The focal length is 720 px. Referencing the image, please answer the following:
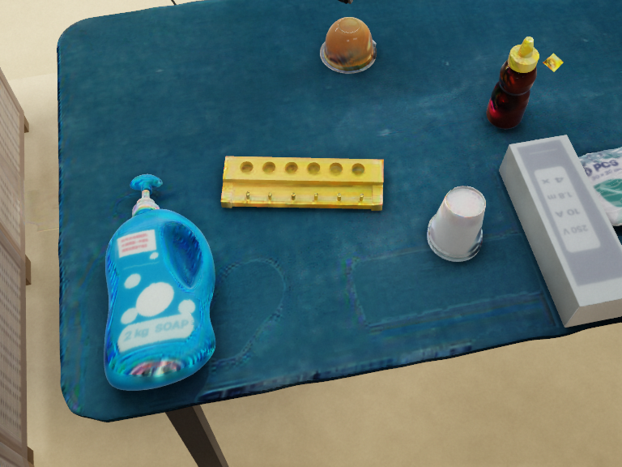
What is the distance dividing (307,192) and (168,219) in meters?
0.198

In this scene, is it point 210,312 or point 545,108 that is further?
point 545,108

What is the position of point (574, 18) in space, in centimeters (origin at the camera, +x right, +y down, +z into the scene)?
(43.7, -35.6, 119.1)

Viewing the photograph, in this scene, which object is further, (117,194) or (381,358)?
(117,194)

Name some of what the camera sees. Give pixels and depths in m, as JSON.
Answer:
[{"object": "dark sauce bottle", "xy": [510, 110], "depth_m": 1.029}, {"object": "white box", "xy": [548, 192], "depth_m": 0.934}, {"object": "white cup", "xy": [458, 218], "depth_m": 0.890}, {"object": "yellow block", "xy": [341, 186], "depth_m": 1.007}, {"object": "blue pump bottle", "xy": [146, 325], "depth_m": 0.842}]

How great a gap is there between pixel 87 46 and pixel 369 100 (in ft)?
1.551

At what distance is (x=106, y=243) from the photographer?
3.212ft

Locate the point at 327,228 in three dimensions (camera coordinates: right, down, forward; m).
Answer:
(0.023, -0.007, 0.986)

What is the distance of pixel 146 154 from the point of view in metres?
1.058

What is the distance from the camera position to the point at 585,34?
1171 mm

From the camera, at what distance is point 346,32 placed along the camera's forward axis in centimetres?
109.9

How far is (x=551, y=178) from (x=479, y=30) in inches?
13.91

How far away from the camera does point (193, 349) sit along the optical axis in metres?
0.835

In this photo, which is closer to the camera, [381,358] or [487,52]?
[381,358]

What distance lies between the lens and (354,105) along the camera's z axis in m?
1.100

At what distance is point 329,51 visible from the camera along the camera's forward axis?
3.695 feet

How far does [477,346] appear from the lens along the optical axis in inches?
35.21

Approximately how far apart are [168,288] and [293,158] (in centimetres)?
27.3
